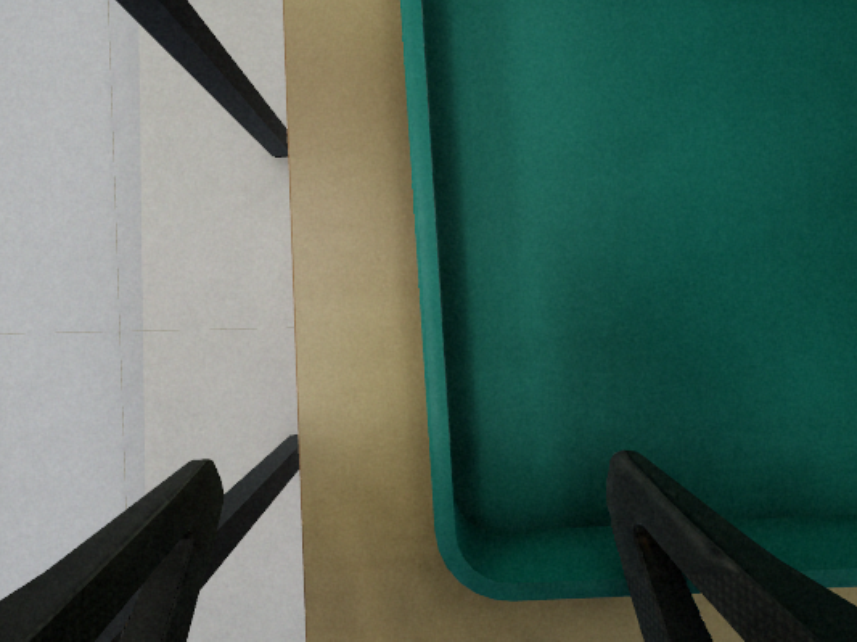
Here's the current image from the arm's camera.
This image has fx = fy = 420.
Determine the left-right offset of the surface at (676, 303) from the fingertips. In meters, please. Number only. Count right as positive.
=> 0.076
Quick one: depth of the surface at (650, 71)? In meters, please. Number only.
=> 0.120
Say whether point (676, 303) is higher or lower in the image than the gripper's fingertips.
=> higher
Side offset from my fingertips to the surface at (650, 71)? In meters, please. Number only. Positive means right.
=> 0.069
